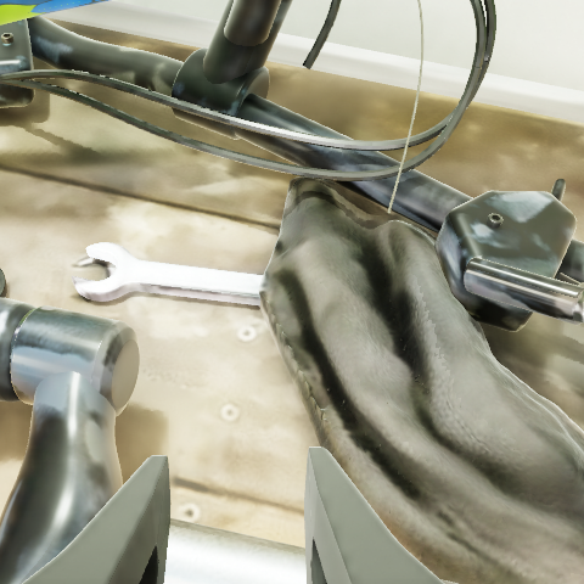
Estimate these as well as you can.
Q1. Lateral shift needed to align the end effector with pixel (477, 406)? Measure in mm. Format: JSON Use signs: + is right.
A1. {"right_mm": 84}

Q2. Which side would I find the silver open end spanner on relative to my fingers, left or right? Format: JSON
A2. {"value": "left"}

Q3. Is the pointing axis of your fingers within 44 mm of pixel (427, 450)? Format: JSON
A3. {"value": false}

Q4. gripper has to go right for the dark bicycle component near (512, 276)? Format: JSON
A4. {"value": true}

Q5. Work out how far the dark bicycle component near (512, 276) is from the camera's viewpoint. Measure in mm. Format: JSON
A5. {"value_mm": 252}

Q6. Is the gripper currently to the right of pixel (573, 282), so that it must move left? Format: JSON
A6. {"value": false}

